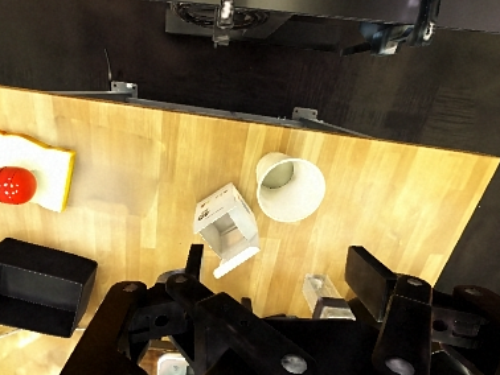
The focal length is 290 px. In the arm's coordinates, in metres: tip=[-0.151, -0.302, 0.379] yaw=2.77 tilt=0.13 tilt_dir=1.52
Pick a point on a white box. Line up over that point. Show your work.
White box: pixel (232, 238)
Where the gripper would land: (232, 148)
Error right in the image ≈ 0.000 m
Error up in the image ≈ -0.142 m
Image right, in the arm's axes = (cos(yaw), sin(yaw)) = (cos(2.77), sin(2.77)) = (-0.932, 0.363)
Image up, in the arm's axes = (-sin(yaw), cos(yaw)) = (-0.363, -0.932)
Move = error right × image right + error up × image up = 0.000 × (-0.932, 0.363) + (-0.142) × (-0.363, -0.932) = (0.052, 0.132) m
Target = tip + move = (-0.151, -0.302) + (0.052, 0.132) = (-0.099, -0.170) m
Length of the move = √(0.052² + 0.132²) = 0.142 m
Already lined up (within 0.02 m)? 0.142 ≥ 0.02, so no
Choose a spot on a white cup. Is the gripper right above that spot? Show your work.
White cup: pixel (278, 190)
Where the gripper would land: (232, 148)
Error right in the image ≈ 0.077 m
Error up in the image ≈ -0.066 m
Image right, in the arm's axes = (cos(yaw), sin(yaw)) = (cos(2.77), sin(2.77)) = (-0.932, 0.363)
Image up, in the arm's axes = (-sin(yaw), cos(yaw)) = (-0.363, -0.932)
Move = error right × image right + error up × image up = 0.077 × (-0.932, 0.363) + (-0.066) × (-0.363, -0.932) = (-0.048, 0.089) m
Target = tip + move = (-0.151, -0.302) + (-0.048, 0.089) = (-0.199, -0.213) m
Length of the move = √((-0.048)² + 0.089²) = 0.101 m
Lined up (within 0.02 m)? 0.101 ≥ 0.02, so no
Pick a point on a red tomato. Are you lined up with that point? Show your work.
Red tomato: pixel (4, 174)
Where the gripper would land: (232, 148)
Error right in the image ≈ -0.324 m
Error up in the image ≈ -0.025 m
Image right, in the arm's axes = (cos(yaw), sin(yaw)) = (cos(2.77), sin(2.77)) = (-0.932, 0.363)
Image up, in the arm's axes = (-sin(yaw), cos(yaw)) = (-0.363, -0.932)
Move = error right × image right + error up × image up = -0.324 × (-0.932, 0.363) + (-0.025) × (-0.363, -0.932) = (0.311, -0.094) m
Target = tip + move = (-0.151, -0.302) + (0.311, -0.094) = (0.160, -0.396) m
Length of the move = √(0.311² + (-0.094)²) = 0.325 m
Lined up (within 0.02 m)? 0.325 ≥ 0.02, so no
